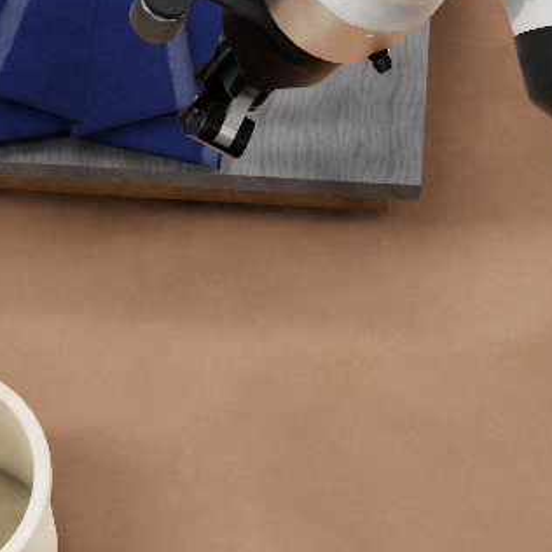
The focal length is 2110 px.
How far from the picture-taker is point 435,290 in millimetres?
1378

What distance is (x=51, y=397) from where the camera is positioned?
53.17 inches

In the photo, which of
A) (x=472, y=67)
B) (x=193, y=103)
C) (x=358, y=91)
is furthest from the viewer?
(x=472, y=67)

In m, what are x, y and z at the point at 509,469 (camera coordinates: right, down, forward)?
(0.145, 0.120, 1.323)

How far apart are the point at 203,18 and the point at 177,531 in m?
0.333

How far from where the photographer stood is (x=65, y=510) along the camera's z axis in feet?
4.320

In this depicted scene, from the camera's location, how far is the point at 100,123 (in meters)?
1.336

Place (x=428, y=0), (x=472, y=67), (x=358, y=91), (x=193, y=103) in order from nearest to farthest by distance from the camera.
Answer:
(x=428, y=0)
(x=193, y=103)
(x=358, y=91)
(x=472, y=67)

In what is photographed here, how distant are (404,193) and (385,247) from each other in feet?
0.218

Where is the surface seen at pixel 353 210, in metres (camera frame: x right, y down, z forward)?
(0.052, -0.044, 1.405)

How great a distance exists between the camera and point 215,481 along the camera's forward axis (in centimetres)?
132.3

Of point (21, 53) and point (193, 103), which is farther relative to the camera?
point (21, 53)

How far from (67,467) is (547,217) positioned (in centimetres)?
35.6

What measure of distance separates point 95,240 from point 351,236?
170mm

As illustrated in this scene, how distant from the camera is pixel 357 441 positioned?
133.3 centimetres

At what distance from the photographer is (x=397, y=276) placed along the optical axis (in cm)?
138.3

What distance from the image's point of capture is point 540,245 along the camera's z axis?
1391 millimetres

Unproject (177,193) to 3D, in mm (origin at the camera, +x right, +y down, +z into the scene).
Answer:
(-66, -55, 1404)

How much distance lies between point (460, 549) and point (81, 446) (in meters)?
0.246

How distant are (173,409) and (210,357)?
1.69 inches

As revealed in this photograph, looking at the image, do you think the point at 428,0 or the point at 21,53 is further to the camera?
the point at 21,53

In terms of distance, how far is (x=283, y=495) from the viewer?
1318mm

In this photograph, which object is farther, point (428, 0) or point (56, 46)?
point (56, 46)
